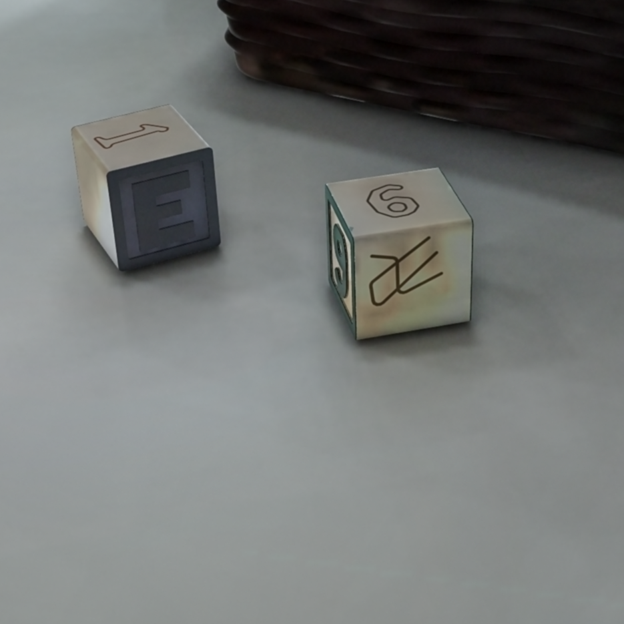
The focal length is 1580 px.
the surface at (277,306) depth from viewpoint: 40.8 cm
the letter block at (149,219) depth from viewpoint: 42.0 cm
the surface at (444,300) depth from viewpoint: 39.1 cm
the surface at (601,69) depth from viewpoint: 45.6 cm
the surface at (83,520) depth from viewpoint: 34.0 cm
